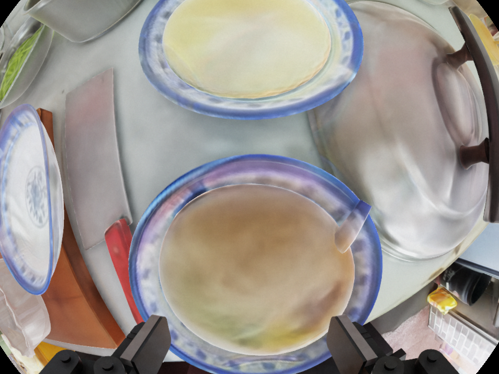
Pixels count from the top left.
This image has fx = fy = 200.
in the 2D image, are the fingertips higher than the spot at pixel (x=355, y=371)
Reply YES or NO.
YES
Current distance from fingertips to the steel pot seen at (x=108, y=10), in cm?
32.1 centimeters
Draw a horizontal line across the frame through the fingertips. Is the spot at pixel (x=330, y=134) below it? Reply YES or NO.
NO
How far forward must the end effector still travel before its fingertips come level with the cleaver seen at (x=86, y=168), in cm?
6.8 centimeters
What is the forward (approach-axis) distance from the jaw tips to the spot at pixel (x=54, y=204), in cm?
0.7 centimeters
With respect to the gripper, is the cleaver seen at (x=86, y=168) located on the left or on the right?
Left
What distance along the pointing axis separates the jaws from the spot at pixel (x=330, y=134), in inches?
2.3 inches
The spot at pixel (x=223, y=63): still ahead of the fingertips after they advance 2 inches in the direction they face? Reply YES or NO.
NO
